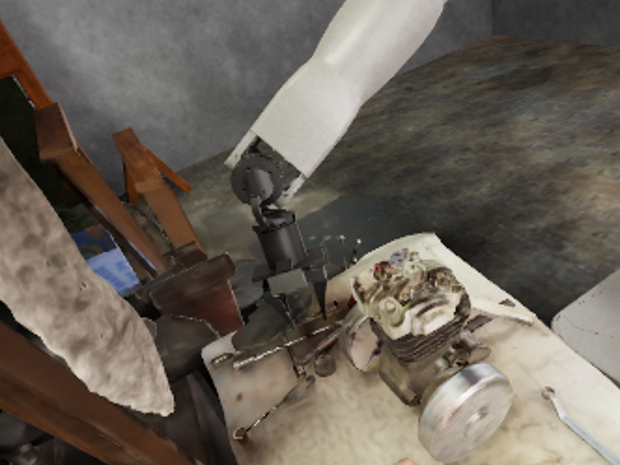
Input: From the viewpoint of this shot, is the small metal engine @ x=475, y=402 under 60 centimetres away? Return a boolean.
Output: True
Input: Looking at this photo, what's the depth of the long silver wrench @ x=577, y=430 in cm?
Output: 48.9 centimetres
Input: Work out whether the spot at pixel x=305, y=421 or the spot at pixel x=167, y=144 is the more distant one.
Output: The spot at pixel x=167, y=144
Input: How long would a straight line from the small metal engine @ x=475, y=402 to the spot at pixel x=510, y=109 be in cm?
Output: 186.6 centimetres
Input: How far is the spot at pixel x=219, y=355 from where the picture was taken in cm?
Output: 75.2 centimetres
